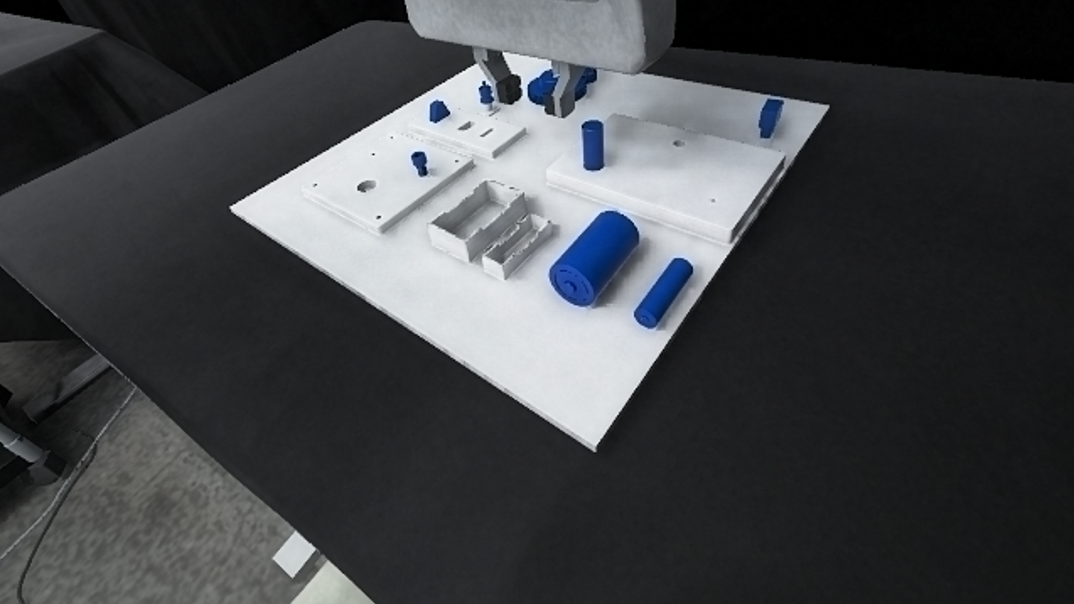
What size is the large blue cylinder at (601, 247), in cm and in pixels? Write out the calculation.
Real size ≈ 6.6 cm
Edges: (562, 296), (627, 216)
Size in the image = √((627 - 562)² + (296 - 216)²) = 103 px
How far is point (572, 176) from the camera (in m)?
0.40
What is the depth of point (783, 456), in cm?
24.0
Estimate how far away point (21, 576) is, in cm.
103.1
